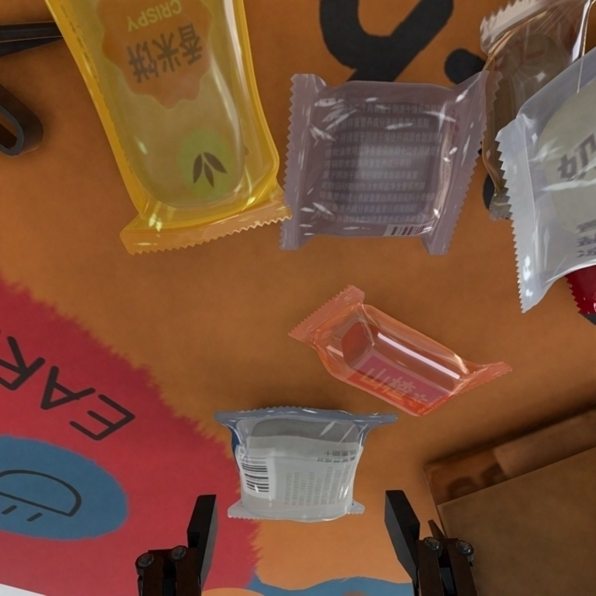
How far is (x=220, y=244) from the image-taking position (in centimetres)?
14.1

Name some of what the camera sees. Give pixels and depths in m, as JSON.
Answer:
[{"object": "yellow rice cracker pack", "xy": [185, 60], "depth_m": 0.091}, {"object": "pale purple snack pack", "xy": [359, 133], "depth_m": 0.104}, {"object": "clear snack packet", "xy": [316, 463], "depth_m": 0.165}, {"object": "orange red wrapped candy", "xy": [353, 334], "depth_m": 0.141}]

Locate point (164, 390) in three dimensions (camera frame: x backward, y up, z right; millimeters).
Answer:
(-176, -40, -58)

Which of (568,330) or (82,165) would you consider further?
(568,330)

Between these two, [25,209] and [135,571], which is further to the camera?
[135,571]

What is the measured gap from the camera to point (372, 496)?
0.23 meters

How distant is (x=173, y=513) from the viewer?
0.23m

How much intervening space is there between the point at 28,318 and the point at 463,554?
0.18 m

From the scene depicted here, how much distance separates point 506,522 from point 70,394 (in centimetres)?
18.8

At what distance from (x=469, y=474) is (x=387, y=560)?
0.11m

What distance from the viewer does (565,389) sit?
0.618 ft

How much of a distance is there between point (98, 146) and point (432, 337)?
0.14 metres

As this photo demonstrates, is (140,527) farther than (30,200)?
Yes

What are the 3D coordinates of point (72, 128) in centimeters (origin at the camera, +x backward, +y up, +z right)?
(-11.9, 4.9, -6.6)

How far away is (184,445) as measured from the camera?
0.643ft

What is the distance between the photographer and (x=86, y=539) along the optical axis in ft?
0.77

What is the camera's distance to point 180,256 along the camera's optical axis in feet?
0.47

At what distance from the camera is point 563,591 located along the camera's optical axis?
0.470 feet
